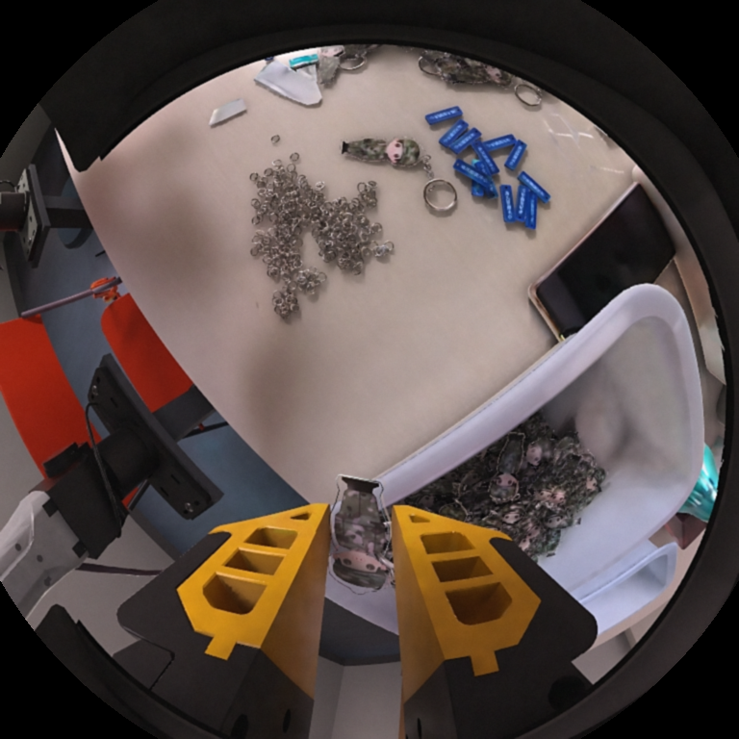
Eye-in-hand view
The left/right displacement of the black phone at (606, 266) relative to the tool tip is 7.5 inches to the right.
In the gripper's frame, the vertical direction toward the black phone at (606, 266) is up.
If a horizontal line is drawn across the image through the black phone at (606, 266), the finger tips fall below it.
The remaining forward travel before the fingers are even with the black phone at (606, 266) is 4.6 inches.
